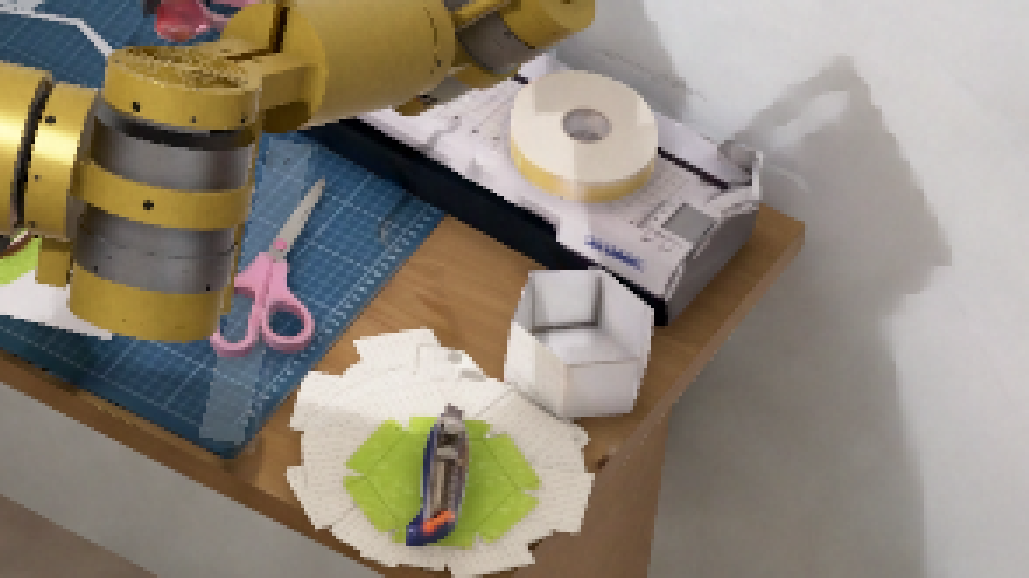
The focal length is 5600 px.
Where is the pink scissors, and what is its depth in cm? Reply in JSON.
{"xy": [278, 296], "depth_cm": 399.6}
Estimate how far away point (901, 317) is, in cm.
410.0
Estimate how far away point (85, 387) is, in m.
3.942
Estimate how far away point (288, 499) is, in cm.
387.4
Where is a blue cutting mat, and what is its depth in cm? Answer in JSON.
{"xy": [358, 218], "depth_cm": 407.4}
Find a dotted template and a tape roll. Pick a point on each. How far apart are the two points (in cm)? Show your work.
Dotted template: at (547, 450), depth ≈ 391.0 cm
Tape roll: at (600, 99), depth ≈ 405.1 cm
Offset across the image ≈ 25.2 cm
Depth offset = 405.1 - 391.0 = 14.1 cm
Total distance = √(offset across the image² + depth offset²) = √(25.2² + 14.1²) = 28.9 cm
